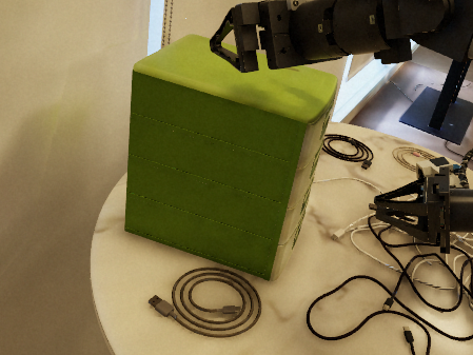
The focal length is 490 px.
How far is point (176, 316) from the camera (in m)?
0.57
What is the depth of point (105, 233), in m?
0.67
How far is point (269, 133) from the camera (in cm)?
56.4
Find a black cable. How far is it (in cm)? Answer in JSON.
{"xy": [386, 307], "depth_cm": 65.2}
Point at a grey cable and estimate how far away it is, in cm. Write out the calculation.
Pixel: (168, 309)
Edge pixels: (175, 282), (255, 323)
Apparent size = sqrt((255 - 175)^2 + (323 - 282)^2) = 90 px
Actual size: about 11.6 cm
Distance = focal length * actual size / apparent size = 490 * 11.6 / 90 = 63.2 cm
